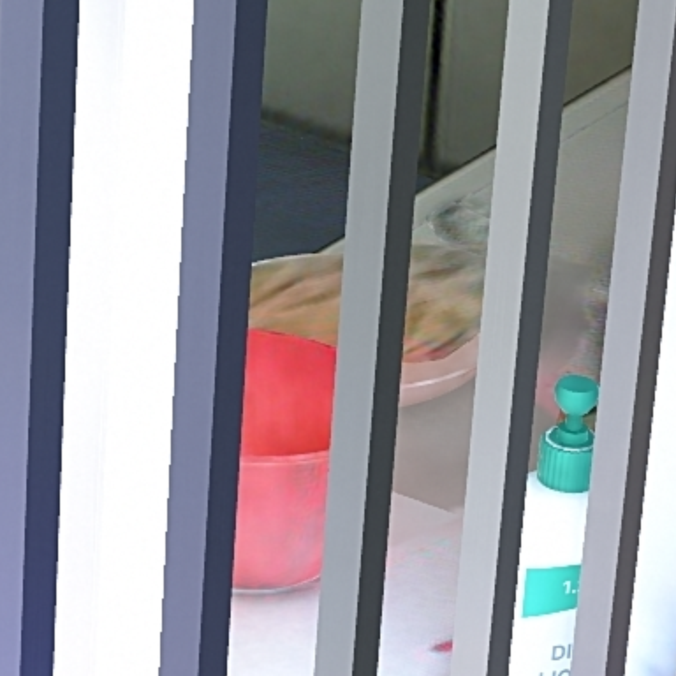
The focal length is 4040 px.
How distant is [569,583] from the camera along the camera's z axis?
2.421m

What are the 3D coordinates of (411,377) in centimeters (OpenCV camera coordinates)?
(5.4, 2.9, 300.5)

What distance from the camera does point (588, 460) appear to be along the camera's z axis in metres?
2.405

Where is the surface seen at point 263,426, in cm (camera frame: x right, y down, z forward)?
(-5.3, 6.2, 284.2)

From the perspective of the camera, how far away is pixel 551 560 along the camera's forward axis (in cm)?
241.0

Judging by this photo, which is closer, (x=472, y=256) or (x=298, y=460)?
(x=298, y=460)

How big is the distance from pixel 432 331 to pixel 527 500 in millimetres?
563

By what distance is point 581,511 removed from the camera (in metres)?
2.411

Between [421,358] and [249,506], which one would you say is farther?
[421,358]

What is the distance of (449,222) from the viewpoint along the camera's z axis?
3.250 meters

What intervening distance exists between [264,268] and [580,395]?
693 millimetres

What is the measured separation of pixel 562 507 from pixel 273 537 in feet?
1.056

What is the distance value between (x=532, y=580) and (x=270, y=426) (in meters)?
0.465

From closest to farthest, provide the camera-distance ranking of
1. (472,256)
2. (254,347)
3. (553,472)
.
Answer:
(553,472) < (254,347) < (472,256)

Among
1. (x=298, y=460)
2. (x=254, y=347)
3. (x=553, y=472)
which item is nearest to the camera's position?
(x=553, y=472)

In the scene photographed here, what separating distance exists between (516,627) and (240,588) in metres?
0.325

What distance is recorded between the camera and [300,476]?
2.658 metres

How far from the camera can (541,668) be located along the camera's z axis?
2.442m

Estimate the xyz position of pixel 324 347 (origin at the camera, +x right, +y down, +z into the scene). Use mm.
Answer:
(-9, 7, 2803)

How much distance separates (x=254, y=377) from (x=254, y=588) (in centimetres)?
19.0

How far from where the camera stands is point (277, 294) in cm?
299.4

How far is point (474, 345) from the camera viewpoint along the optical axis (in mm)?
3033

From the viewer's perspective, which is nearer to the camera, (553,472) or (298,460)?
(553,472)
